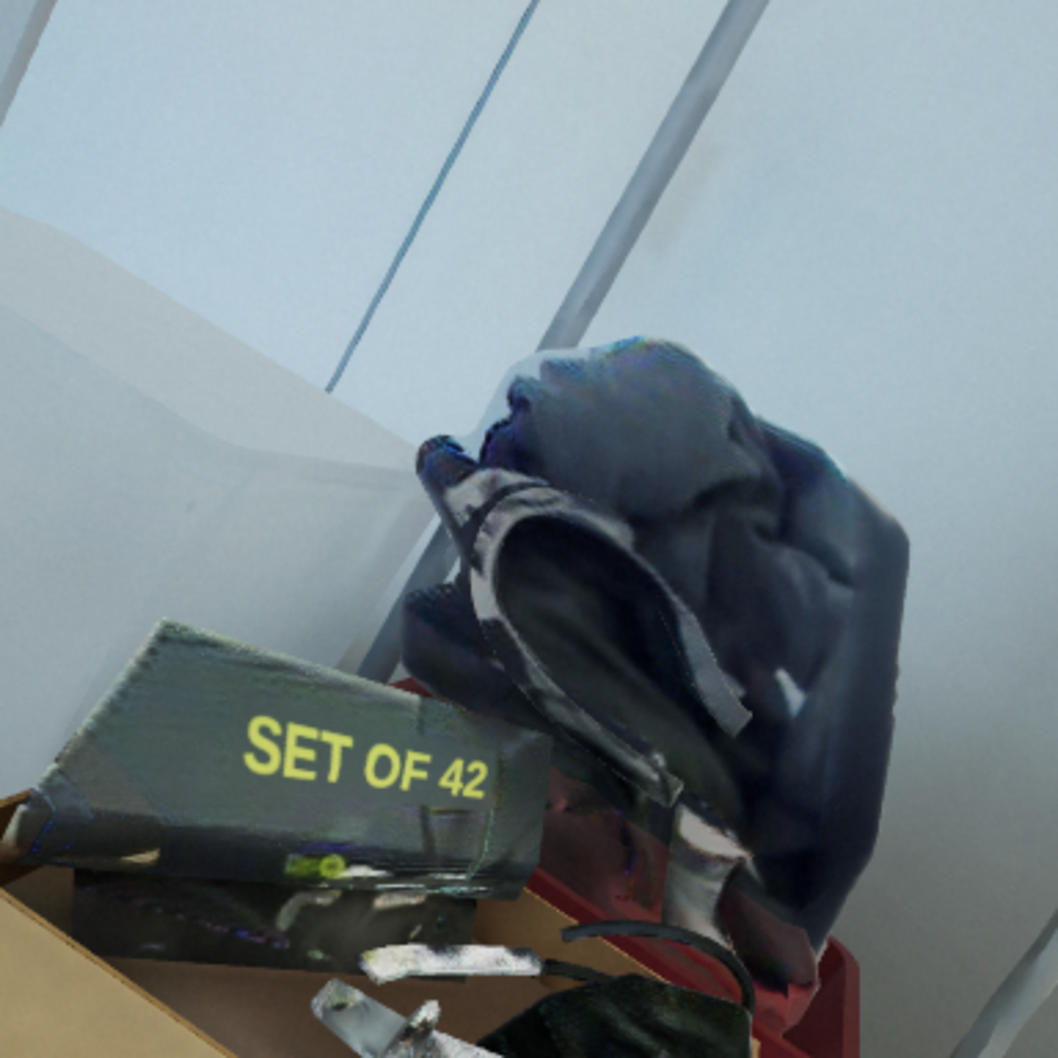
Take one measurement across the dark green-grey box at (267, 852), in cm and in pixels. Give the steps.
True span ≈ 14.1 cm
Edge pixels: (233, 966), (325, 667)
Span in the image = √((325 - 233)² + (966 - 667)²) = 313 px
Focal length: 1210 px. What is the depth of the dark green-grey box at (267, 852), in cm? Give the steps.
Depth = focal length × true span / span in the image = 1210 × 14.1 / 313 = 54.5 cm
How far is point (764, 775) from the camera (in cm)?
66.9
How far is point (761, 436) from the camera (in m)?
0.693
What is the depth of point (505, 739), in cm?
59.4
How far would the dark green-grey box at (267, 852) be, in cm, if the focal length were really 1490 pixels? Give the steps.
Depth = focal length × true span / span in the image = 1490 × 14.1 / 313 = 67.1 cm
